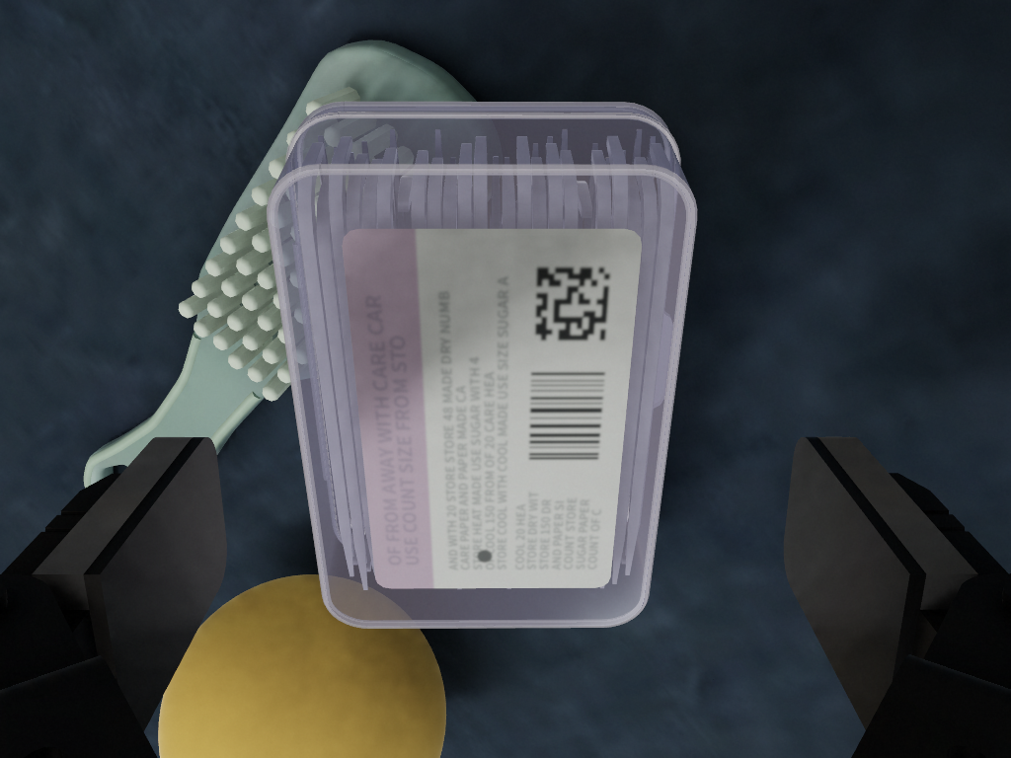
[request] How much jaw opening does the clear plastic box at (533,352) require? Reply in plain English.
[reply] The breadth of the clear plastic box at (533,352) is about 0.058 m.
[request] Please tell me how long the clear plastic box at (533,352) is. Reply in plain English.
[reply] The longest measurement of the clear plastic box at (533,352) is around 0.091 m.
